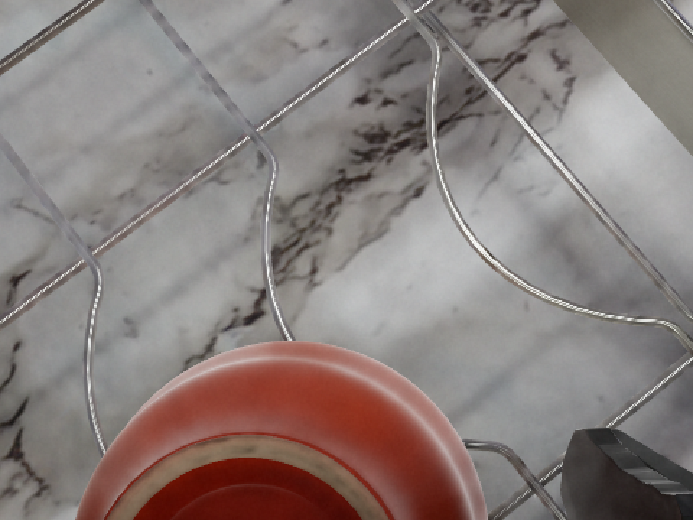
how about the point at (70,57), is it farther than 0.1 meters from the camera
yes

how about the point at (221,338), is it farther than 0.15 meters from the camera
yes

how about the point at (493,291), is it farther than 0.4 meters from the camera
no

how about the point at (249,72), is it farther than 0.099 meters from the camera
yes

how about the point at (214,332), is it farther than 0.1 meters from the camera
yes

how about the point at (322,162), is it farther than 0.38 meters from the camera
no

